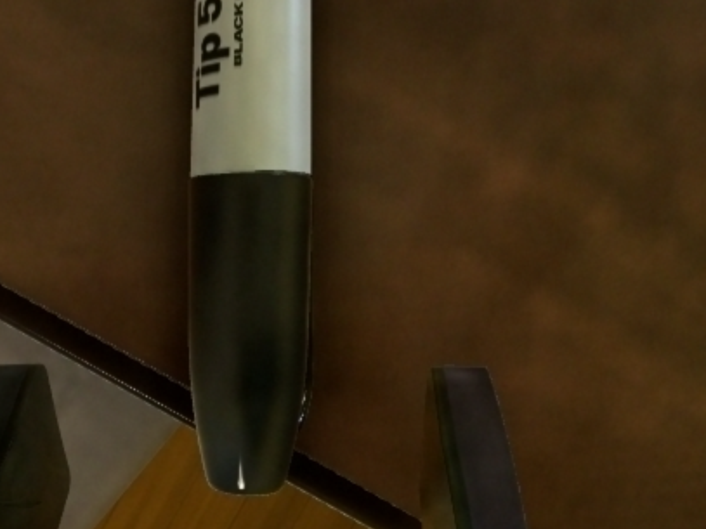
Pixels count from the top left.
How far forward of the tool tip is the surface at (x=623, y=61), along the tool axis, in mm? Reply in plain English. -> The surface at (x=623, y=61) is 65 millimetres ahead.
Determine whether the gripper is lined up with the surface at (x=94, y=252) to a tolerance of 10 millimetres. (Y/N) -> N.
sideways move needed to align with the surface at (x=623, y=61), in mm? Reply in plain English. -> 62 millimetres right.
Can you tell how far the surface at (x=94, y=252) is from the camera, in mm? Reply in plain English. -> That's 163 millimetres.
